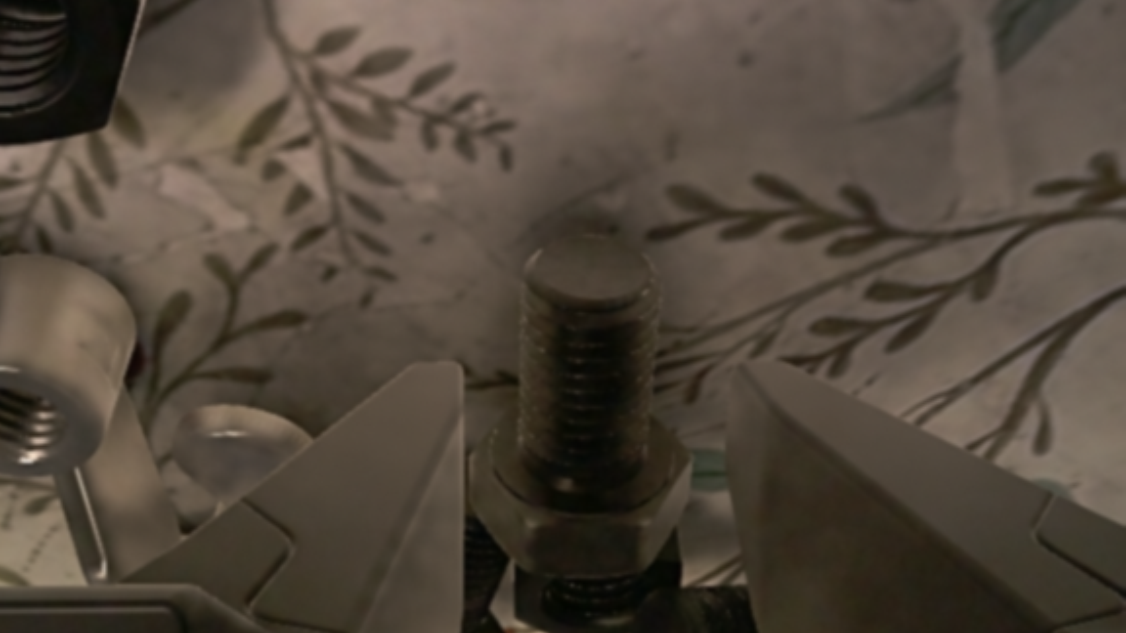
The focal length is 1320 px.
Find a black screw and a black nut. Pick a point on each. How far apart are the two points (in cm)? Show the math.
Black screw: at (616, 485), depth ≈ 14.1 cm
Black nut: at (0, 79), depth ≈ 9.9 cm
Difference in the image plane ≈ 6.2 cm
Depth difference = 14.1 - 9.9 = 4.2 cm
Straight-line distance = sqrt(difference in the image plane^2 + depth difference^2) = sqrt(6.2^2 + 4.2^2) = 7.5 cm
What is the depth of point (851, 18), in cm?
12.2
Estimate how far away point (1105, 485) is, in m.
0.173
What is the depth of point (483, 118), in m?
0.129
